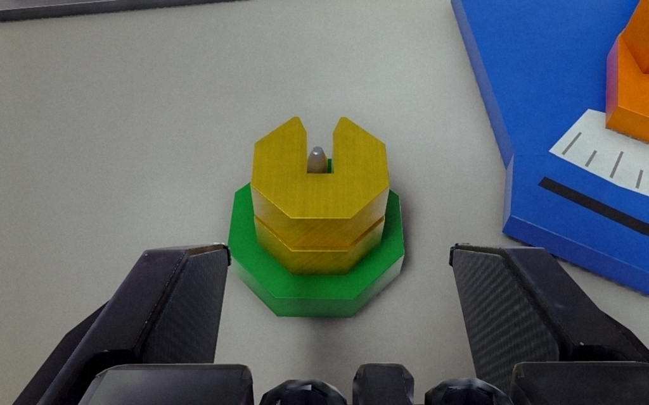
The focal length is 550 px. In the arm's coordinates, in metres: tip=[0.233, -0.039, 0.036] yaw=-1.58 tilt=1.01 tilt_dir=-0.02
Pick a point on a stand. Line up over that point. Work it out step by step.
Stand: at (246, 252)
Spot straight below the gripper: (339, 347)
Error right in the picture: about -0.027 m
Error up in the picture: about 0.024 m
Picture right, in the arm's axes = (cos(yaw), sin(yaw)) = (cos(-1.58), sin(-1.58)) = (-0.009, -1.000)
Picture up, in the arm's axes = (-sin(yaw), cos(yaw)) = (1.000, -0.009)
Move = error right * picture right + error up * picture up = -0.027 * (-0.009, -1.000) + 0.024 * (1.000, -0.009) = (0.024, 0.027) m
Target = tip + move = (0.233, -0.039) + (0.024, 0.027) = (0.257, -0.012) m
Distance to move = sqrt(0.024^2 + 0.027^2) = 0.036 m
Lined up before the move (within 0.02 m)? 0.036 >= 0.02, so no
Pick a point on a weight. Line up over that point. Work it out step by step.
Weight: at (305, 218)
Spot straight below the gripper: (339, 347)
Error right in the picture: about -0.009 m
Error up in the picture: about 0.018 m
Picture right, in the arm's axes = (cos(yaw), sin(yaw)) = (cos(-1.58), sin(-1.58)) = (-0.009, -1.000)
Picture up, in the arm's axes = (-sin(yaw), cos(yaw)) = (1.000, -0.009)
Move = error right * picture right + error up * picture up = -0.009 * (-0.009, -1.000) + 0.018 * (1.000, -0.009) = (0.018, 0.009) m
Target = tip + move = (0.233, -0.039) + (0.018, 0.009) = (0.251, -0.030) m
Distance to move = sqrt(0.018^2 + 0.009^2) = 0.02012 m
Lined up before the move (within 0.02 m)? 0.02012 >= 0.02, so no
